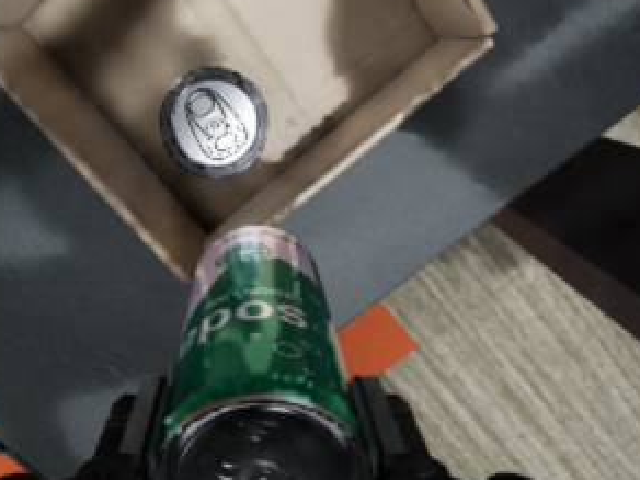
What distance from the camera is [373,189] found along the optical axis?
0.45 m

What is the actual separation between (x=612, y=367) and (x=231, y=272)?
1333 mm

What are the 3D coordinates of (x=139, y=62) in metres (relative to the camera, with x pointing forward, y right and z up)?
(0.402, -0.120, 0.116)

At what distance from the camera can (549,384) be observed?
4.411 feet

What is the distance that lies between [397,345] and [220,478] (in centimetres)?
117.0

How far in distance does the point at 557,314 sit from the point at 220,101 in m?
1.15

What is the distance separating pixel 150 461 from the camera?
0.14 m

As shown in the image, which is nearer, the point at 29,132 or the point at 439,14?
the point at 439,14

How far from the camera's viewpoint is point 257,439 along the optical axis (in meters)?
0.14

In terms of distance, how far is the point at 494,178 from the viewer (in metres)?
0.46

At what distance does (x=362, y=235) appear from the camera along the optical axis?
462 millimetres

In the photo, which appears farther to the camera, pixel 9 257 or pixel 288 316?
pixel 9 257

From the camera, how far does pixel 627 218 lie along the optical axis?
671 mm

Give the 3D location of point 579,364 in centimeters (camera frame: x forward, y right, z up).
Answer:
(133.6, 53.5, -26.6)

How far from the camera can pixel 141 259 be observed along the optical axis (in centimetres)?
45.0

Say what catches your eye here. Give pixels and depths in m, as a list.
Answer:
- green can (244,408): 0.134 m

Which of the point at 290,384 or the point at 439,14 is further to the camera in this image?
the point at 439,14

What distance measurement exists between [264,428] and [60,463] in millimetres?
448
